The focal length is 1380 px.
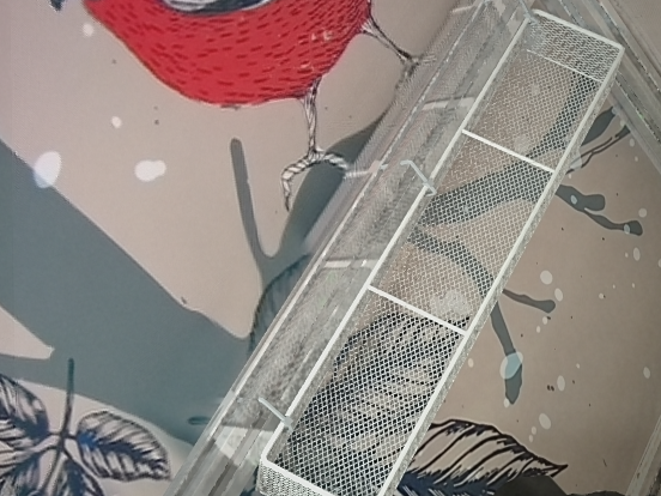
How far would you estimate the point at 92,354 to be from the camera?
86.5cm

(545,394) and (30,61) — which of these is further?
(545,394)

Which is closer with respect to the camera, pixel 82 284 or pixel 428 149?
pixel 82 284

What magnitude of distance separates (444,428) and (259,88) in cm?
30.0

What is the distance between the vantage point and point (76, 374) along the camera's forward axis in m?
0.85

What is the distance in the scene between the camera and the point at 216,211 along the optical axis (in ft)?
3.09

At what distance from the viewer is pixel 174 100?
928 mm

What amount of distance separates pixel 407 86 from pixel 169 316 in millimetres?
292

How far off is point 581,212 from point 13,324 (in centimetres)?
55.4

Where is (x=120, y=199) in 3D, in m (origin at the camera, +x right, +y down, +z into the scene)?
(-0.136, -0.031, 0.892)

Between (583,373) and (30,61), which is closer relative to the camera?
(30,61)

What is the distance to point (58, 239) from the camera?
2.815 ft

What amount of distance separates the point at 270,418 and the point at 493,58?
351 mm

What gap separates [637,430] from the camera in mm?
1224

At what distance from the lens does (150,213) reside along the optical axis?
2.973ft

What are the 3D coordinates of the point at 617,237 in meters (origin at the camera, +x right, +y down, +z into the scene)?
(0.255, -0.009, 1.226)

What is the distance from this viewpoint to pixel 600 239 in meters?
1.21
